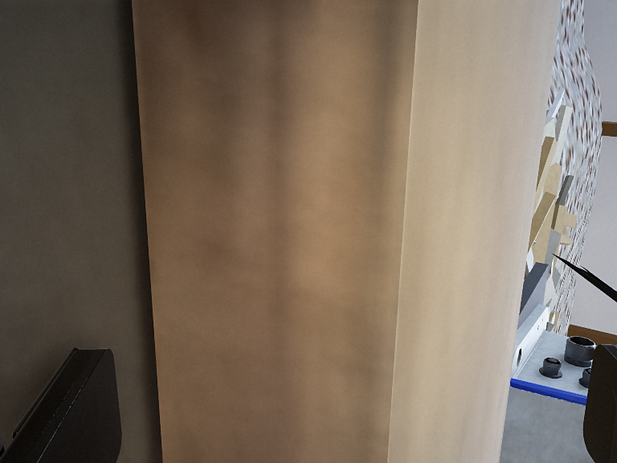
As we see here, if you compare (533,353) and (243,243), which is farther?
(533,353)

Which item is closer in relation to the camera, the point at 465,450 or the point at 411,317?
the point at 411,317

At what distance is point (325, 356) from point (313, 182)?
0.103 ft

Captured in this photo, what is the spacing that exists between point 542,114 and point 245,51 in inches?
5.98

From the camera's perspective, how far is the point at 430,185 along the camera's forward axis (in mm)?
107

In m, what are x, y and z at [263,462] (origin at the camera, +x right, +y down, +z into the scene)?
(-0.009, 0.046, 0.125)

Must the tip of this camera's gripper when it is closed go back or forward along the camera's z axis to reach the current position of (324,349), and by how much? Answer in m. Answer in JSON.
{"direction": "back", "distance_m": 0.018}

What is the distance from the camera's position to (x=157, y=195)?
0.12 meters

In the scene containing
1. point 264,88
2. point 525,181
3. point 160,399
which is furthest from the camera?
point 525,181

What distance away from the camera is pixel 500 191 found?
16.9cm

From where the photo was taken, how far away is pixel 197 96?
0.11 meters

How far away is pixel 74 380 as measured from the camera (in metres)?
0.10

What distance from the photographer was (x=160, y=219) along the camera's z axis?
12.0 cm

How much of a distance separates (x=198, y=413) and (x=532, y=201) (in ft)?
0.51

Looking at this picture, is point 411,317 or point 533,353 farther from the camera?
point 533,353

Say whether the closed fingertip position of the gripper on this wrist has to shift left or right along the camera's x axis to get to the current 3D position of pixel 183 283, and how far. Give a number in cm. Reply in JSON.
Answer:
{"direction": "left", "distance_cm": 3.2}

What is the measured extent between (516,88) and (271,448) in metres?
0.11

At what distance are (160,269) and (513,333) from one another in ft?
0.56

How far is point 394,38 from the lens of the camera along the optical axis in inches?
3.54

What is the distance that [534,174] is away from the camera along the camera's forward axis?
228 mm

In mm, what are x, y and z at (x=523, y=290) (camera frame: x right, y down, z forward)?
(194, 53, 567)

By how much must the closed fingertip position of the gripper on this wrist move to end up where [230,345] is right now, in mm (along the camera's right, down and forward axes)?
(-23, -4, -8)

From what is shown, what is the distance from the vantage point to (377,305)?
103 millimetres

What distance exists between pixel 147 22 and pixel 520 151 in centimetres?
12.4

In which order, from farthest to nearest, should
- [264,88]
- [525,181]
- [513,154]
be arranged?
[525,181] > [513,154] > [264,88]

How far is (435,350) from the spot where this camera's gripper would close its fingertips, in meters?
0.02

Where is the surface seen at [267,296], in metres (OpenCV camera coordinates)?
(-0.007, 0.012, 0.113)
